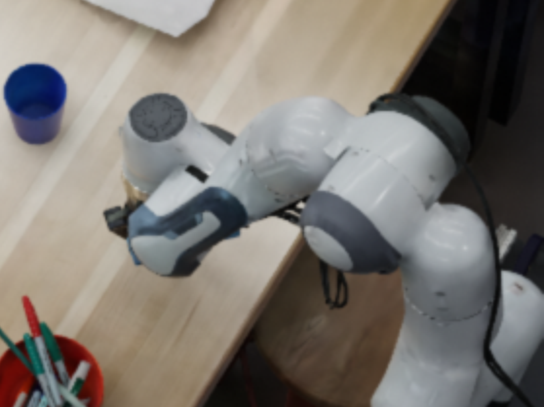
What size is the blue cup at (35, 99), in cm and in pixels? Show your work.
True size ≈ 10.8 cm
Endpoints: (35, 62), (35, 144)
Size in pixels = 144 - 62 = 82 px
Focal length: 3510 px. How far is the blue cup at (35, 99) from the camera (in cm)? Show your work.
Distance from the camera = focal length × true size / size in pixels = 3510 × 10.8 / 82 = 462.3 cm
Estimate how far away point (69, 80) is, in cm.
460.9
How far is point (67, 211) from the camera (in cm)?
452.3
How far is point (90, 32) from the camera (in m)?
4.64
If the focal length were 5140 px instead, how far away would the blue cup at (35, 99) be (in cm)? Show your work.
Distance from the camera = focal length × true size / size in pixels = 5140 × 10.8 / 82 = 677.0 cm
